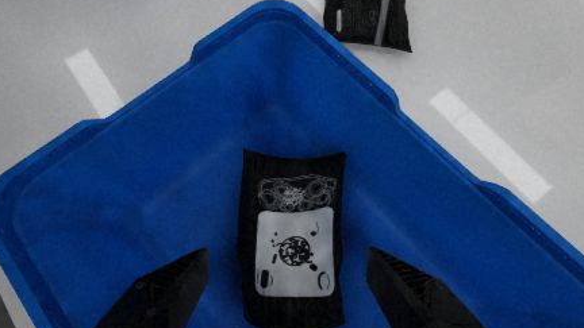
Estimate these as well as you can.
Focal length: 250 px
Q: Depth to the black packet at pixel (296,234), please. Reply in plain English.
A: The camera is separated from the black packet at pixel (296,234) by 178 mm.
Q: For this image, determine the depth of the spot at (52,288). Reply in plain English.
A: The z-distance from the camera to the spot at (52,288) is 130 mm.
Q: Which lies at the greater depth: the spot at (43,154) or the spot at (166,312)? Reply in plain English.
A: Of the spot at (43,154) and the spot at (166,312), the more remote from the camera is the spot at (43,154).
Q: the depth at the spot at (70,149)? Reply in plain English.
A: The camera is separated from the spot at (70,149) by 152 mm.
Q: How distant is the black packet at pixel (296,234) from the spot at (166,312)? Reply in plain English.
A: A straight line from the spot at (166,312) to the black packet at pixel (296,234) would be 98 mm long.
Q: How far away does the spot at (406,128) sit from the point where this was shot? Reply in plain English.
A: The distance from the camera to the spot at (406,128) comes out to 167 mm.
